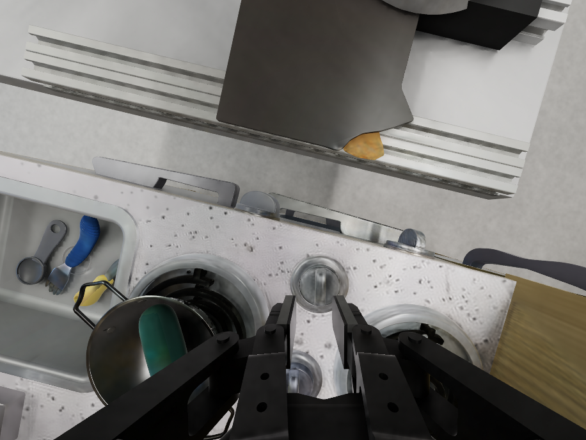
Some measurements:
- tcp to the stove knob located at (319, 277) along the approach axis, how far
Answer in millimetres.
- 42 mm
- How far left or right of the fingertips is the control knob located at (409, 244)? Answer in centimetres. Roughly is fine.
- right by 12 cm
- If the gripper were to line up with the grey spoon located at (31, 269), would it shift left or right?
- left
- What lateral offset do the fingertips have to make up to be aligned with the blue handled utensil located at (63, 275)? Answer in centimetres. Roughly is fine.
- left by 32 cm
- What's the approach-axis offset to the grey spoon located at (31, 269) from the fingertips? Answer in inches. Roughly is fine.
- 5 in
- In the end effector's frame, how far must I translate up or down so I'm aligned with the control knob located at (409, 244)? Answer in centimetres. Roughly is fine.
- up by 3 cm
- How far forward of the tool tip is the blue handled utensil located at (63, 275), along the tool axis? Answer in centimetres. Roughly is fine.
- 13 cm
